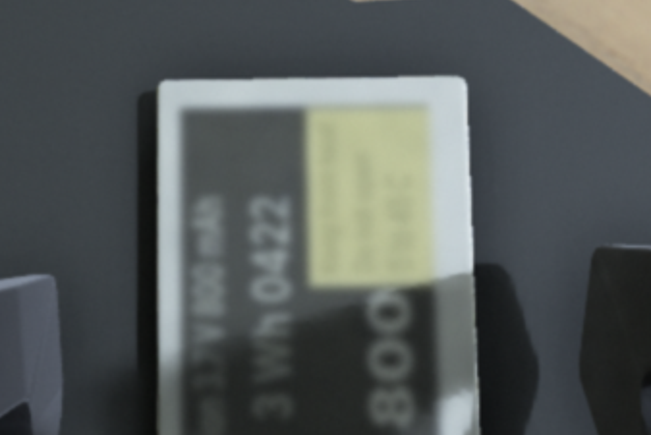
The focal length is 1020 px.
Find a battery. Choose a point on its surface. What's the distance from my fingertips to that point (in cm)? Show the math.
Where the fingertips would meet: at (321, 324), depth ≈ 10.1 cm
Battery: at (294, 395), depth ≈ 10.5 cm
Ahead = object depth - fingertip depth = 10.5 - 10.1 = 0.4 cm
Right of the fingertips ≈ -0.2 cm
Down from the fingertips ≈ 0.8 cm
Straight-line distance = √(ahead² + right² + down²) = √(0.4² + (-0.2)² + 0.8²) = 0.9 cm
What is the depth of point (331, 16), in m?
0.115
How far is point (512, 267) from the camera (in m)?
0.112
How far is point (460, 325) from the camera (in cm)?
10.6
